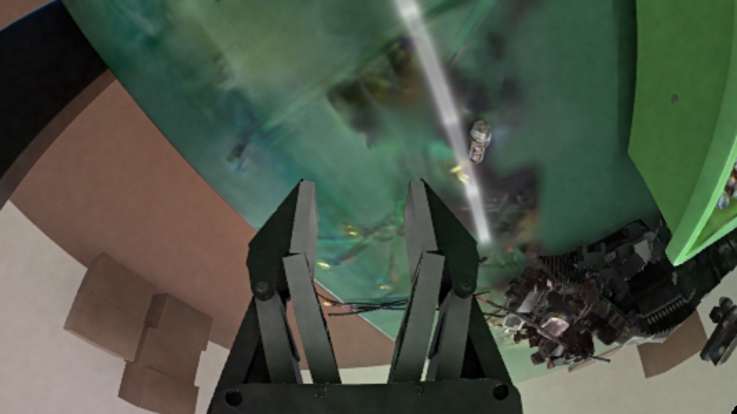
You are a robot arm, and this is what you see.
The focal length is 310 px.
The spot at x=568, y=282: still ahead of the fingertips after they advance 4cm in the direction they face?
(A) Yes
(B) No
B
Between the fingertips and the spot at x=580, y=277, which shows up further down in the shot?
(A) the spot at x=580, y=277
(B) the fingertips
A
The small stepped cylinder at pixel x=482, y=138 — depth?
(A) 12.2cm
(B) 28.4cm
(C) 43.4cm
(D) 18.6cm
D
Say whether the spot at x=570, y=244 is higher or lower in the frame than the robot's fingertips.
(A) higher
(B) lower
B
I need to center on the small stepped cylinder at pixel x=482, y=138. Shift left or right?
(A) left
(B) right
B
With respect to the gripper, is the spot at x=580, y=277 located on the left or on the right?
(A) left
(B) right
B
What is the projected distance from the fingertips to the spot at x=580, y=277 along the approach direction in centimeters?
1.6cm
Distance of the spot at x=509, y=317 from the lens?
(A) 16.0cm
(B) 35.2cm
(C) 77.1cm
B
